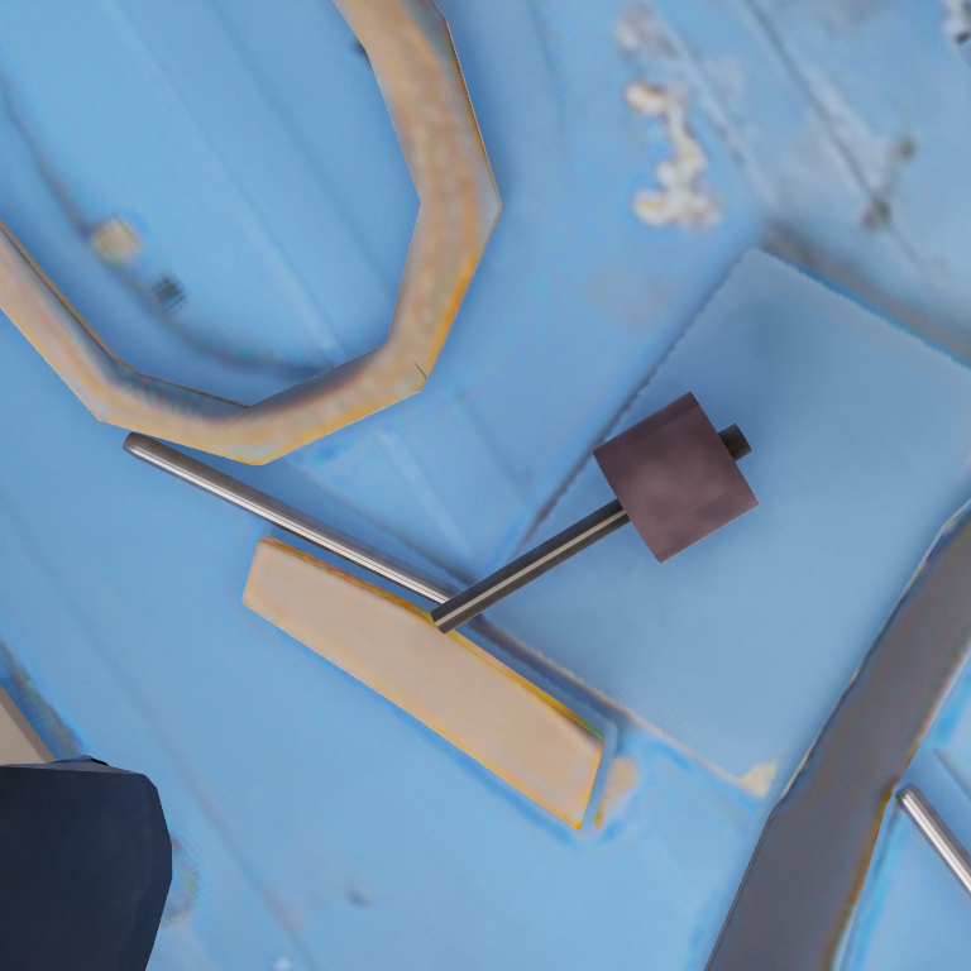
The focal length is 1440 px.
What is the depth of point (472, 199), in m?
0.17
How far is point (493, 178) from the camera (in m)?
0.17
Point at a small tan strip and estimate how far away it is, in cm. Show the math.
Position in the image: (359, 617)
Opposite edges: (254, 553), (594, 782)
Size in pixels = √((594 - 254)² + (782 - 553)²) = 410 px
Actual size ≈ 4.8 cm
Depth = focal length × actual size / size in pixels = 1440 × 4.8 / 410 = 16.9 cm
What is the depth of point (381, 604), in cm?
16.9
